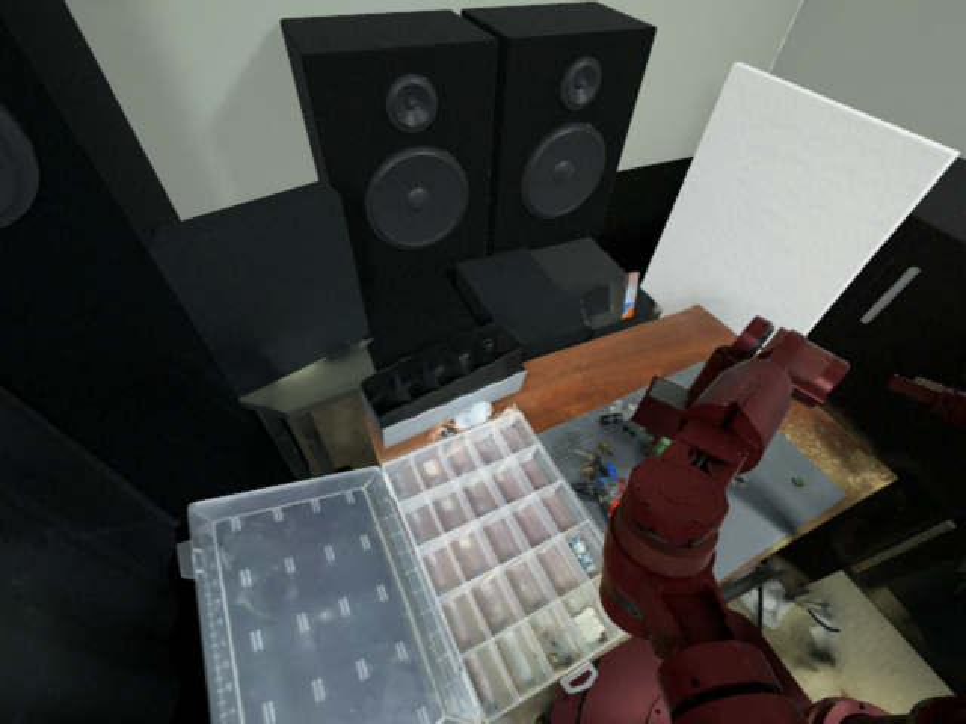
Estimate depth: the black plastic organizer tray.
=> 74.6 centimeters
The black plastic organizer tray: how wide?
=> 12.0 centimeters
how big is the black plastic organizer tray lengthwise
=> 28.2 centimeters
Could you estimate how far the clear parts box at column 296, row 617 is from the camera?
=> 49.2 centimeters
